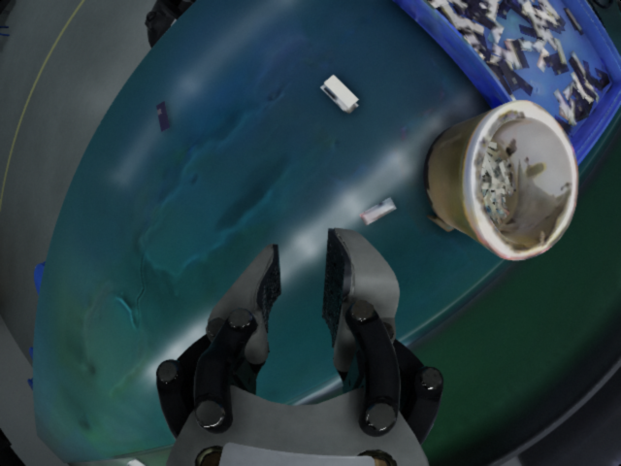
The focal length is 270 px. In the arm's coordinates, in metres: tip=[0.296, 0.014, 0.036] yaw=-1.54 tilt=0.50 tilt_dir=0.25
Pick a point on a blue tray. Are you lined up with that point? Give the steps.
Blue tray: pixel (546, 97)
Going straight down, the gripper lands at: (321, 210)
Gap right in the image ≈ 0.245 m
Gap up in the image ≈ 0.138 m
Image right, in the arm's axes = (cos(yaw), sin(yaw)) = (cos(-1.54), sin(-1.54)) = (0.031, -1.000)
Image up, in the arm's axes = (-sin(yaw), cos(yaw)) = (1.000, 0.031)
Move = gap right · image right + gap up · image up = 0.245 · (0.031, -1.000) + 0.138 · (1.000, 0.031) = (0.146, -0.241) m
New position = tip + move = (0.296, 0.014) + (0.146, -0.241) = (0.442, -0.227) m
Length of the move = √(0.146² + (-0.241)²) = 0.282 m
Lined up (within 0.02 m)? 0.282 ≥ 0.02, so no
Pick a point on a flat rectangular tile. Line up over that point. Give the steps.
Flat rectangular tile: pixel (380, 209)
Going straight down, the gripper lands at: (321, 210)
Gap right in the image ≈ 0.055 m
Gap up in the image ≈ 0.003 m
Image right, in the arm's axes = (cos(yaw), sin(yaw)) = (cos(-1.54), sin(-1.54)) = (0.031, -1.000)
Image up, in the arm's axes = (-sin(yaw), cos(yaw)) = (1.000, 0.031)
Move = gap right · image right + gap up · image up = 0.055 · (0.031, -1.000) + 0.003 · (1.000, 0.031) = (0.005, -0.055) m
New position = tip + move = (0.296, 0.014) + (0.005, -0.055) = (0.301, -0.041) m
Length of the move = √(0.005² + (-0.055)²) = 0.055 m
Already lined up (within 0.02 m)? 0.055 ≥ 0.02, so no
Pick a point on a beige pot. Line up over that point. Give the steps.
Beige pot: pixel (537, 144)
Going straight down, the gripper lands at: (321, 210)
Gap right in the image ≈ 0.175 m
Gap up in the image ≈ 0.072 m
Image right, in the arm's axes = (cos(yaw), sin(yaw)) = (cos(-1.54), sin(-1.54)) = (0.031, -1.000)
Image up, in the arm's axes = (-sin(yaw), cos(yaw)) = (1.000, 0.031)
Move = gap right · image right + gap up · image up = 0.175 · (0.031, -1.000) + 0.072 · (1.000, 0.031) = (0.077, -0.173) m
New position = tip + move = (0.296, 0.014) + (0.077, -0.173) = (0.373, -0.159) m
Length of the move = √(0.077² + (-0.173)²) = 0.189 m
Already lined up (within 0.02 m)? 0.189 ≥ 0.02, so no
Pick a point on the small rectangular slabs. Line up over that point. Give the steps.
Small rectangular slabs: pixel (578, 94)
Going straight down, the gripper lands at: (321, 210)
Gap right in the image ≈ 0.305 m
Gap up in the image ≈ 0.157 m
Image right, in the arm's axes = (cos(yaw), sin(yaw)) = (cos(-1.54), sin(-1.54)) = (0.031, -1.000)
Image up, in the arm's axes = (-sin(yaw), cos(yaw)) = (1.000, 0.031)
Move = gap right · image right + gap up · image up = 0.305 · (0.031, -1.000) + 0.157 · (1.000, 0.031) = (0.166, -0.300) m
New position = tip + move = (0.296, 0.014) + (0.166, -0.300) = (0.462, -0.286) m
Length of the move = √(0.166² + (-0.300)²) = 0.343 m
Already lined up (within 0.02 m)? 0.343 ≥ 0.02, so no
